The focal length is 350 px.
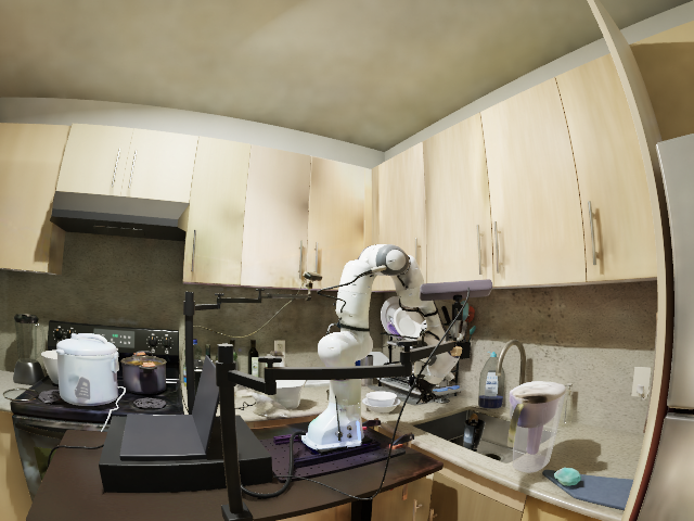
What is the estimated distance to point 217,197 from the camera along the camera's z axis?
167.2cm

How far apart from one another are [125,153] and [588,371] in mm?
2350

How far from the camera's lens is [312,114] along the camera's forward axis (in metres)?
2.072

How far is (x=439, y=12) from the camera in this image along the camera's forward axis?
3.757 ft

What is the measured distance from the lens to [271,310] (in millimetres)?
2072

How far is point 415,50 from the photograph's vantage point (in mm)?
1417

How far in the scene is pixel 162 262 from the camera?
178.0 centimetres

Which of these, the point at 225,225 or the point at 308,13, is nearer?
the point at 308,13

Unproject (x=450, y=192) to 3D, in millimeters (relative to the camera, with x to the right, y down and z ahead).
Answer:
(480, -314, 1532)

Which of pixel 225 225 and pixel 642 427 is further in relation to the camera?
pixel 225 225

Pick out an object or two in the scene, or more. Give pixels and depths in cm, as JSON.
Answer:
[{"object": "water filter pitcher", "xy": [530, 450], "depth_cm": 79.7}, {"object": "cabinet door", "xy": [447, 154], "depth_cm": 155.8}, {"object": "dish soap bottle", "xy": [493, 389], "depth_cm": 145.9}]

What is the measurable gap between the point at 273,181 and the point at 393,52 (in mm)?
927

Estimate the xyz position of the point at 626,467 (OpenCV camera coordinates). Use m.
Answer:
(0.850, 0.629, 0.671)

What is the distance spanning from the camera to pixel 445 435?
1439 mm

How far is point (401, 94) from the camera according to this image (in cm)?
182.1

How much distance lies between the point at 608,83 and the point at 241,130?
2043mm

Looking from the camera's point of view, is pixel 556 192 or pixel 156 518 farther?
pixel 556 192

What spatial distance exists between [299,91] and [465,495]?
2.072 metres
